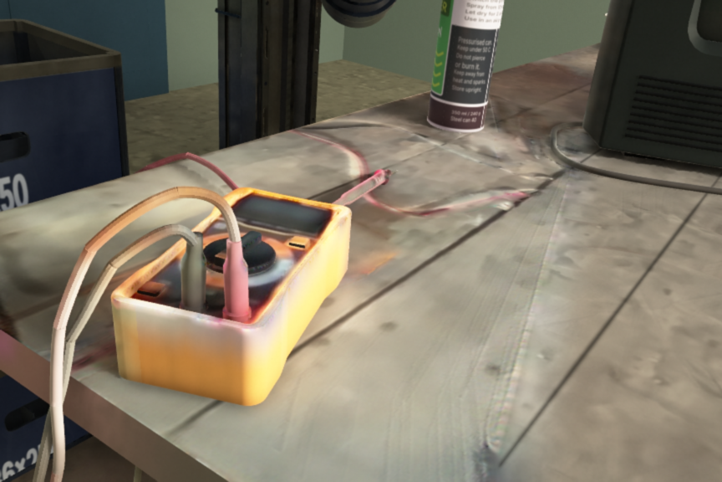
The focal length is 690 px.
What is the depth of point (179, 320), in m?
0.267
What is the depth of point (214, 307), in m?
0.280
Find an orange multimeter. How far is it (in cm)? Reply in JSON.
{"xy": [218, 308], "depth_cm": 27.9}
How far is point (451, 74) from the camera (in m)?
0.627
